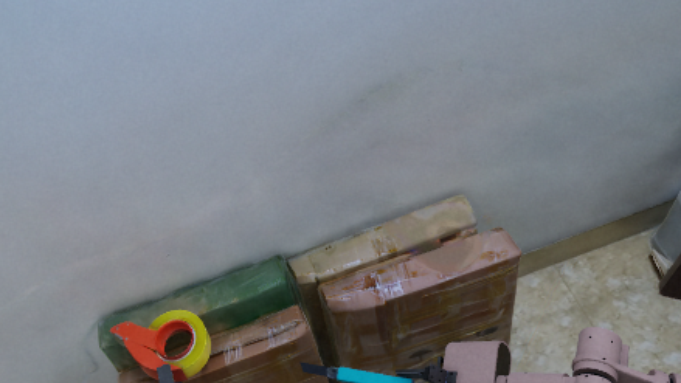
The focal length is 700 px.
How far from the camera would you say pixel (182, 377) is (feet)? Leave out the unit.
4.4
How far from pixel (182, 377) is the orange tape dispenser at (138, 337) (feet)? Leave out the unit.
0.4
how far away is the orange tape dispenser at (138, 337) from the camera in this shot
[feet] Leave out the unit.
4.4
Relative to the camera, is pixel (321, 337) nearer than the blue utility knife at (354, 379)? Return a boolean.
False
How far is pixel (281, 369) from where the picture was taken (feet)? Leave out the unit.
4.8
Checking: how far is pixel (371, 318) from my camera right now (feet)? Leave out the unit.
4.9
